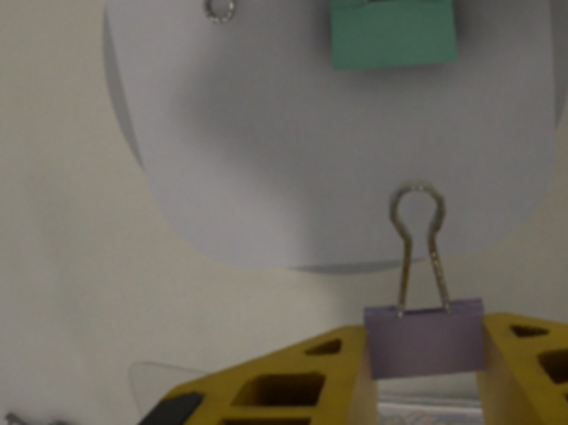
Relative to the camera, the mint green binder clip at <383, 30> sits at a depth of 11.6 centimetres.
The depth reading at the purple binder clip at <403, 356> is 8.5 centimetres.
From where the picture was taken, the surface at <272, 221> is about 15.6 centimetres away.
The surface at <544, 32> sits 11.5 centimetres from the camera.
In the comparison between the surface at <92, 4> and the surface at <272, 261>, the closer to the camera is the surface at <92, 4>.
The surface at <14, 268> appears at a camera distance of 19.3 centimetres.
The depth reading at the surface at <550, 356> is 6.6 centimetres.
